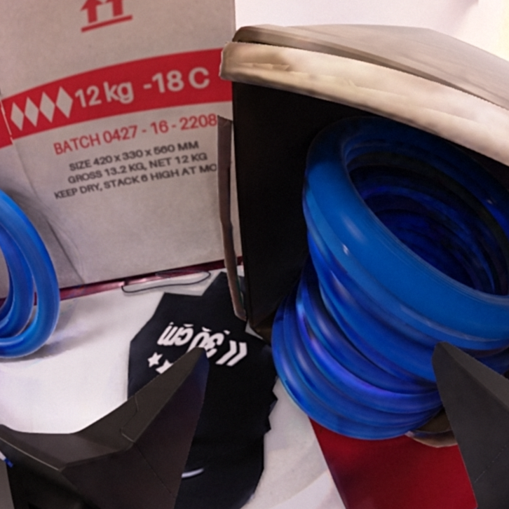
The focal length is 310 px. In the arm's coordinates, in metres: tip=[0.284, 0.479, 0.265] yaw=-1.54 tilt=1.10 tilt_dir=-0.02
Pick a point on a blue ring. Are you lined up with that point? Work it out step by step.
Blue ring: at (321, 360)
Spot straight below the gripper: (278, 437)
Error right in the picture ~ 0.047 m
Error up in the picture ~ 0.089 m
Picture right, in the arm's axes = (cos(yaw), sin(yaw)) = (cos(-1.54), sin(-1.54)) = (0.031, -1.000)
Picture up, in the arm's axes = (-sin(yaw), cos(yaw)) = (1.000, 0.031)
Move = error right * picture right + error up * picture up = 0.047 * (0.031, -1.000) + 0.089 * (1.000, 0.031) = (0.090, -0.044) m
New position = tip + move = (0.284, 0.479) + (0.090, -0.044) = (0.374, 0.435) m
Length of the move = sqrt(0.090**2 + (-0.044)**2) = 0.100 m
Lined up (within 0.02 m)? 0.100 >= 0.02, so no
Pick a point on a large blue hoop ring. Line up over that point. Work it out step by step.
Large blue hoop ring: at (24, 230)
Spot straight below the gripper: (278, 437)
Error right in the picture ~ -0.333 m
Error up in the picture ~ 0.150 m
Picture right, in the arm's axes = (cos(yaw), sin(yaw)) = (cos(-1.54), sin(-1.54)) = (0.031, -1.000)
Picture up, in the arm's axes = (-sin(yaw), cos(yaw)) = (1.000, 0.031)
Move = error right * picture right + error up * picture up = -0.333 * (0.031, -1.000) + 0.150 * (1.000, 0.031) = (0.140, 0.338) m
New position = tip + move = (0.284, 0.479) + (0.140, 0.338) = (0.424, 0.817) m
Length of the move = sqrt(0.140**2 + 0.338**2) = 0.366 m
Lined up before moving (within 0.02 m)? 0.366 >= 0.02, so no
